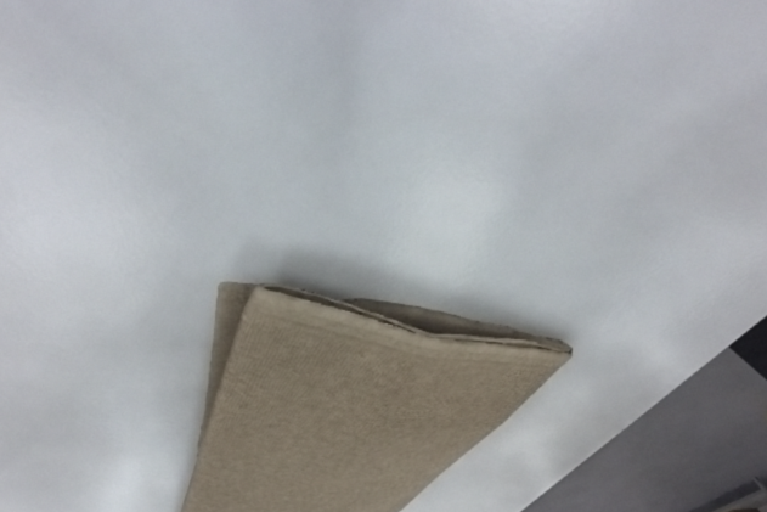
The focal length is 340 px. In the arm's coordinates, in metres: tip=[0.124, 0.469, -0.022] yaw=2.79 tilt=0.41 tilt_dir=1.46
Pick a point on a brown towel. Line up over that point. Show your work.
Brown towel: pixel (374, 417)
Going straight down, the gripper lands at: (377, 342)
Error right in the picture ~ -0.002 m
Error up in the picture ~ -0.061 m
Picture right, in the arm's axes = (cos(yaw), sin(yaw)) = (cos(2.79), sin(2.79)) = (-0.939, 0.344)
Picture up, in the arm's axes = (-sin(yaw), cos(yaw)) = (-0.344, -0.939)
Move = error right * picture right + error up * picture up = -0.002 * (-0.939, 0.344) + (-0.061) * (-0.344, -0.939) = (0.023, 0.057) m
New position = tip + move = (0.124, 0.469) + (0.023, 0.057) = (0.147, 0.526) m
Distance to move = sqrt(0.023**2 + 0.057**2) = 0.061 m
Lined up to begin with (within 0.02 m)? 0.061 >= 0.02, so no
